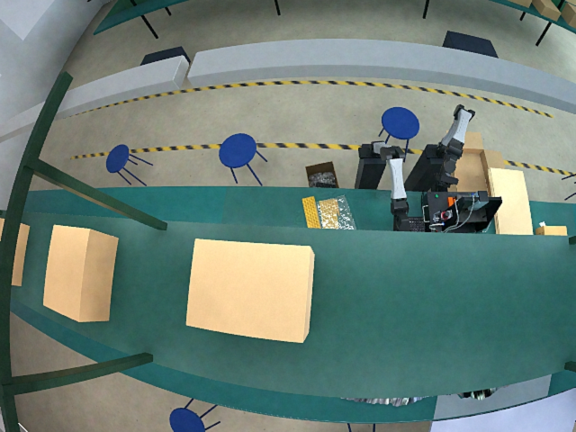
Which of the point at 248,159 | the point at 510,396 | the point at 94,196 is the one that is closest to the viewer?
the point at 94,196

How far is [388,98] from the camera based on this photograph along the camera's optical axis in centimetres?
253.3

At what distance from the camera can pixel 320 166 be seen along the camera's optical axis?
6.960 feet

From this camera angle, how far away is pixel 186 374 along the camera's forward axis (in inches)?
56.27

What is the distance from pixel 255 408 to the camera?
1.32 metres

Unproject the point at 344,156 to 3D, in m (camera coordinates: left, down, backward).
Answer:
(-0.506, -0.539, -2.437)

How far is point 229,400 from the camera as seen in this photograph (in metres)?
1.35

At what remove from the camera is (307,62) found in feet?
1.46

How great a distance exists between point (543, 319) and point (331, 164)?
176.0 centimetres

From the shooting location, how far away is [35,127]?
1.685 feet

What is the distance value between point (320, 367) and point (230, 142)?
176.8 centimetres

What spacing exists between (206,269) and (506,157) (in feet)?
9.49

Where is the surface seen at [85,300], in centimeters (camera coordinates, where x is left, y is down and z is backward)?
(90.4, 37.6, -98.0)

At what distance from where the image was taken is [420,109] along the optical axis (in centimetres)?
244.9

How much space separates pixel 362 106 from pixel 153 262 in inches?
91.67

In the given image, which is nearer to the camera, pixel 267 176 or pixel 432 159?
pixel 432 159

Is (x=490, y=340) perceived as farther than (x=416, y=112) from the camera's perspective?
No
